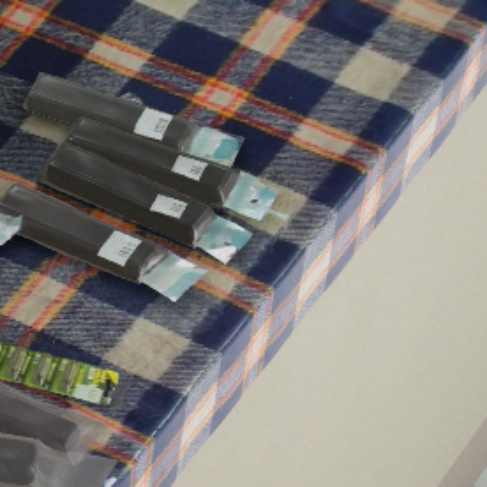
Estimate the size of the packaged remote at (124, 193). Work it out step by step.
Actual span ≈ 21.0 cm
Edges: (47, 159), (243, 245)
Span in pixels = √((243 − 47)² + (245 − 159)²) = 214 px
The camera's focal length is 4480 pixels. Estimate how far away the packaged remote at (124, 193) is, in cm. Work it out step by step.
Depth = focal length × actual span ÷ span in pixels = 4480 × 21.0 ÷ 214 = 439.6 cm
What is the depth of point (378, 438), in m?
5.012
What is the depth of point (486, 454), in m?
5.579
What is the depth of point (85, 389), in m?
4.147
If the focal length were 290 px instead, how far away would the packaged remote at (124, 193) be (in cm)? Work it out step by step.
Depth = focal length × actual span ÷ span in pixels = 290 × 21.0 ÷ 214 = 28.5 cm
